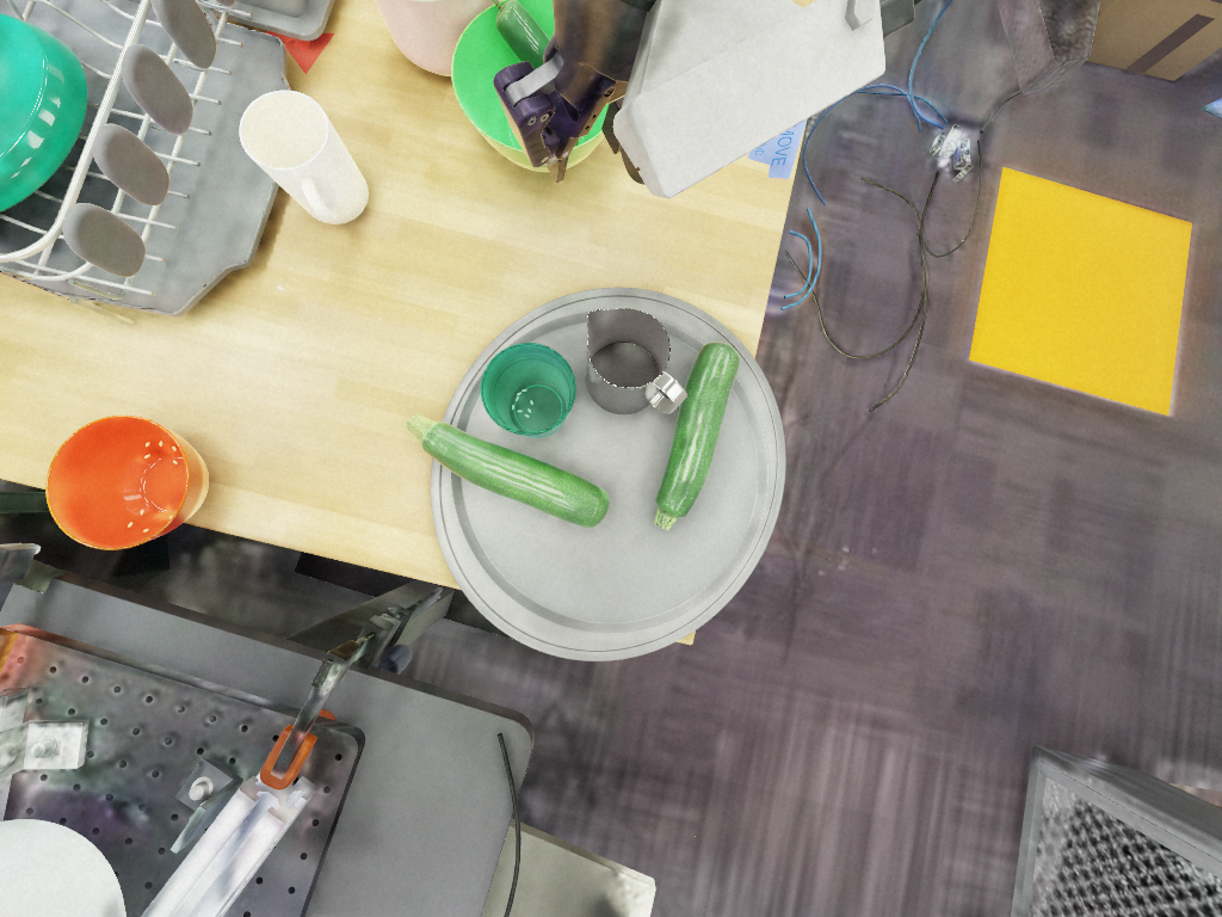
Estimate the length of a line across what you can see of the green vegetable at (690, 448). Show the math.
True span ≈ 18.0 cm
Edge pixels: (668, 529), (721, 341)
Apparent span = √((721 - 668)² + (529 - 341)²) = 195 px
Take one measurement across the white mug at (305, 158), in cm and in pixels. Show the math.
True span ≈ 6.7 cm
Edge pixels: (280, 184), (335, 129)
Apparent span = √((335 - 280)² + (184 - 129)²) = 78 px
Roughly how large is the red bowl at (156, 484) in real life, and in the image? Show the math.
True span ≈ 10.6 cm
Edge pixels: (94, 421), (153, 539)
Apparent span = √((153 - 94)² + (539 - 421)²) = 132 px
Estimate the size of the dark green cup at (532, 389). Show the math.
True span ≈ 7.6 cm
Edge pixels: (483, 373), (572, 403)
Apparent span = √((572 - 483)² + (403 - 373)²) = 94 px
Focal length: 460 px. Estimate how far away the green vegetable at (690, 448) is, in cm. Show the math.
Distance from the camera = focal length × true span / apparent span = 460 × 18.0 / 195 = 42.5 cm
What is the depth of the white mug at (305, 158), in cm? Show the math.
Distance from the camera = focal length × true span / apparent span = 460 × 6.7 / 78 = 39.5 cm
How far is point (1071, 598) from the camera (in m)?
1.205
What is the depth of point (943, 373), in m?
1.248
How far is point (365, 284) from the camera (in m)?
0.454
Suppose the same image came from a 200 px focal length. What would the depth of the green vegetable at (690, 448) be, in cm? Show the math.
Distance from the camera = focal length × true span / apparent span = 200 × 18.0 / 195 = 18.5 cm
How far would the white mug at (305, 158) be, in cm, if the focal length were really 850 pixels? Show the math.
Distance from the camera = focal length × true span / apparent span = 850 × 6.7 / 78 = 73.0 cm
